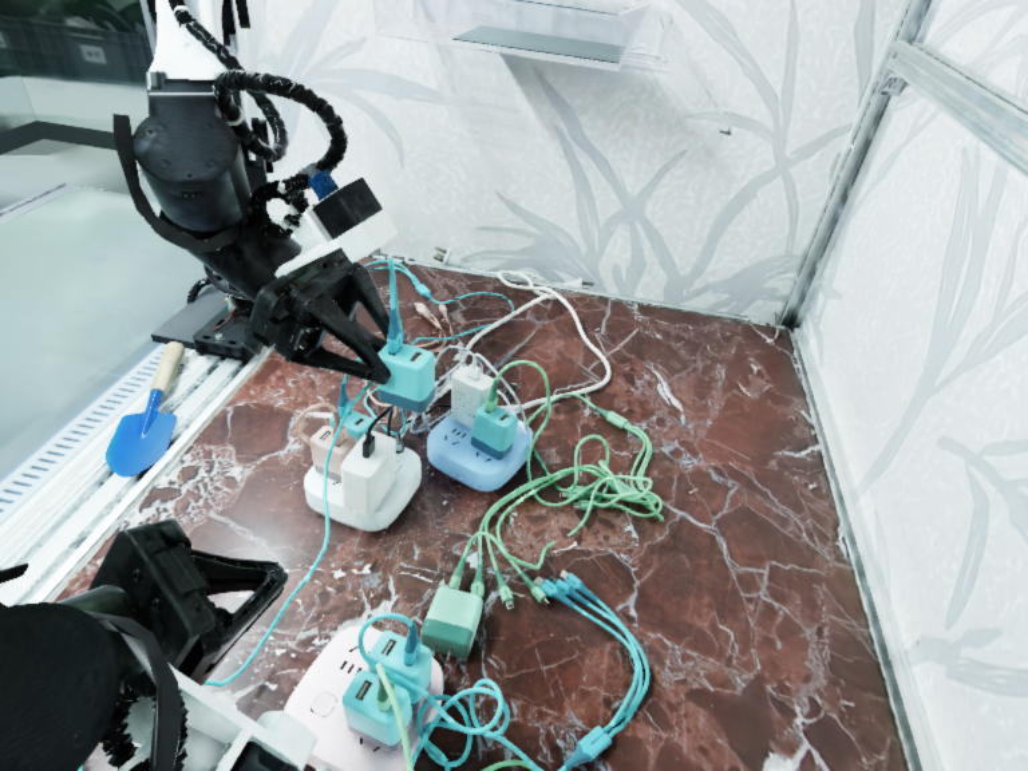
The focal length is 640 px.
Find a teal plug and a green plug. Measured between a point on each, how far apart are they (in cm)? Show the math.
Teal plug: pixel (412, 367), depth ≈ 47.8 cm
Green plug: pixel (441, 629), depth ≈ 51.5 cm
Offset across the image ≈ 21.2 cm
Depth offset = 51.5 - 47.8 = 3.7 cm
Straight-line distance = √(offset across the image² + depth offset²) = √(21.2² + 3.7²) = 21.5 cm
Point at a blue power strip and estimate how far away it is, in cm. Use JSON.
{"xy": [443, 441], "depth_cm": 68.4}
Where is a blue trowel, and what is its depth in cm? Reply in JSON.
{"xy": [137, 453], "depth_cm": 66.6}
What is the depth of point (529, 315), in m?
0.96
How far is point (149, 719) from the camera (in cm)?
29.9
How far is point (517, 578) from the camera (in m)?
0.59
